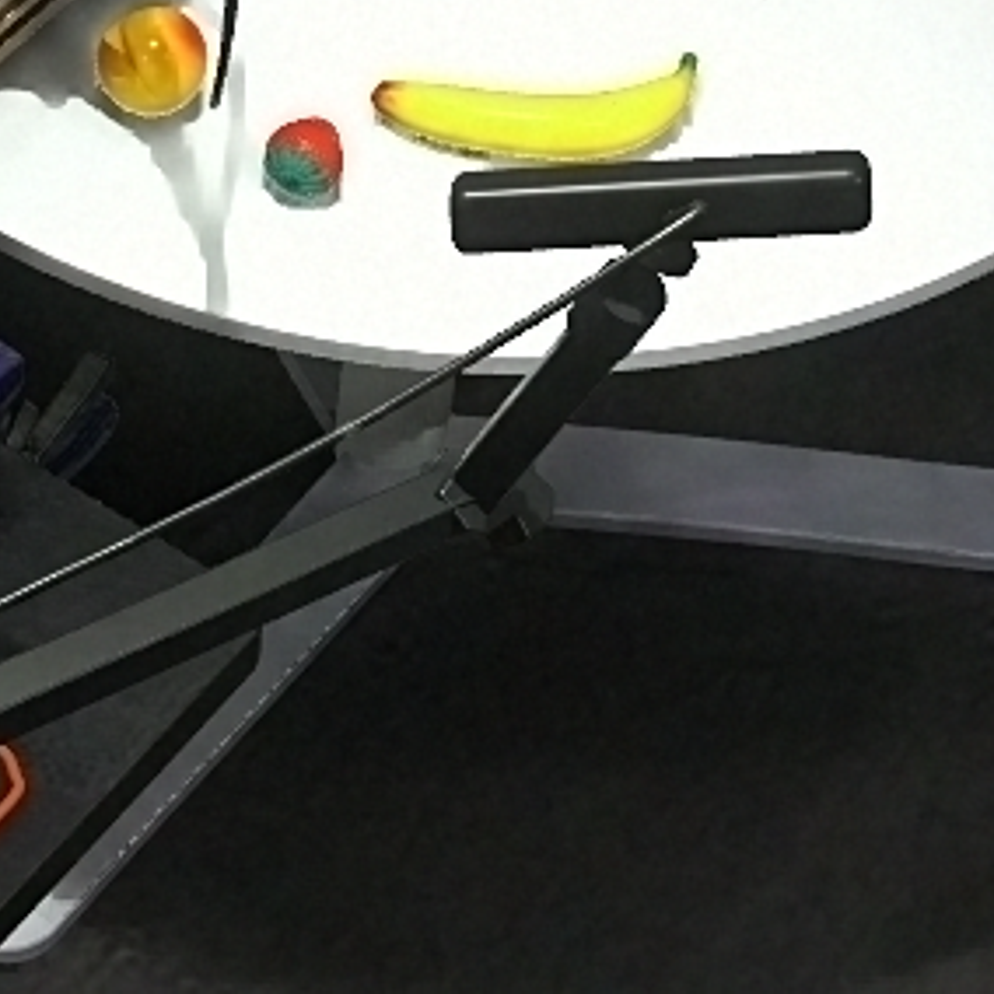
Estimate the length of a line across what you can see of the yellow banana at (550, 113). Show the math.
Actual size ~ 15.7 cm
Edge pixels: (403, 128), (685, 101)
Size in pixels = sqrt((685 - 403)**2 + (128 - 101)**2) = 283 px
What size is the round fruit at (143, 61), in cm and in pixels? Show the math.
Actual size ~ 6.1 cm
Edge pixels: (94, 61), (205, 61)
Size in pixels = 205 - 94 = 111 px
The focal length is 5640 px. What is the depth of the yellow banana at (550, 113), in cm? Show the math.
Depth = focal length * actual size / size in pixels = 5640 * 15.7 / 283 = 312.9 cm
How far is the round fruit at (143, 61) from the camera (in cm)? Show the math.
Depth = focal length * actual size / size in pixels = 5640 * 6.1 / 111 = 309.9 cm
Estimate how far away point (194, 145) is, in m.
3.105
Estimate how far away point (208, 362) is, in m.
3.954
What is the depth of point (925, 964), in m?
3.666
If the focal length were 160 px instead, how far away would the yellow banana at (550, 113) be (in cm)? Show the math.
Depth = focal length * actual size / size in pixels = 160 * 15.7 / 283 = 8.9 cm
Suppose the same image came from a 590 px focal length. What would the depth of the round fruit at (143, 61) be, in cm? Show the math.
Depth = focal length * actual size / size in pixels = 590 * 6.1 / 111 = 32.4 cm
